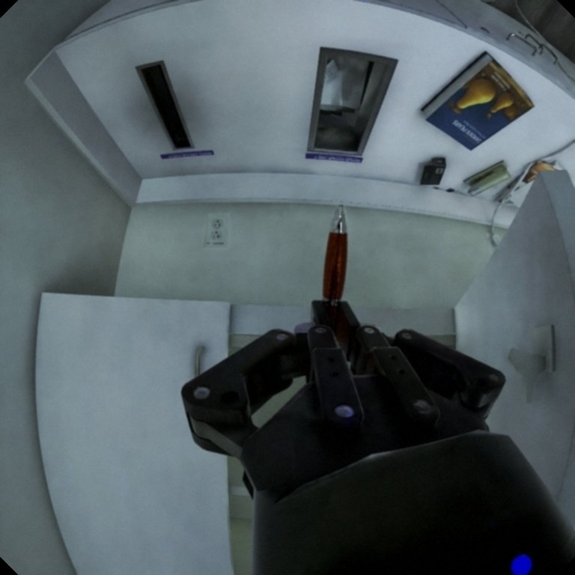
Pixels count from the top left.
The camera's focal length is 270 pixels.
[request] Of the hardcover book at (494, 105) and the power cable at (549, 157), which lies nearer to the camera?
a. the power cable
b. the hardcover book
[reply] b
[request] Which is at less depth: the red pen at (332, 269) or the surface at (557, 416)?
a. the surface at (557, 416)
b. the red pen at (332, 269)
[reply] a
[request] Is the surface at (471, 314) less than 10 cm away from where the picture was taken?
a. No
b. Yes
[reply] a
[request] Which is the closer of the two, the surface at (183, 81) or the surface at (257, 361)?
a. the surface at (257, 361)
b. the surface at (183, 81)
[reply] a
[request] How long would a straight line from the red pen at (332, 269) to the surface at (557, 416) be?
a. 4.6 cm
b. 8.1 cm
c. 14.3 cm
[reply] c
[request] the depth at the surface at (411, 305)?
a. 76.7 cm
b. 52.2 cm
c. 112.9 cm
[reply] a
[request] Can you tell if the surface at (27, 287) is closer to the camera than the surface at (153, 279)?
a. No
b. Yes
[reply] b
